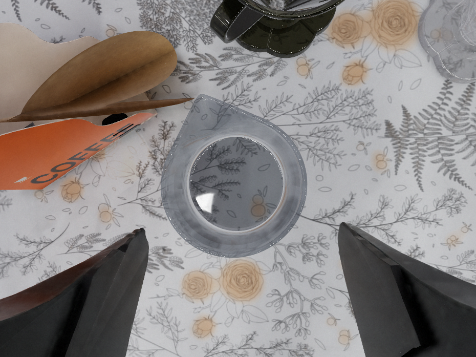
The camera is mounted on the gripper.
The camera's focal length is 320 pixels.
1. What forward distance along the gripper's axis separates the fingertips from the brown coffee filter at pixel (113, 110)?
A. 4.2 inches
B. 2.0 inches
A.
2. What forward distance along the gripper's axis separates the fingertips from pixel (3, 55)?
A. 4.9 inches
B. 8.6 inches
A.
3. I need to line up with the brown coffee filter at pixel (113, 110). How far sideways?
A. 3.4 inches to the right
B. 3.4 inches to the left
B.
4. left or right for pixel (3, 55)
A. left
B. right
A.
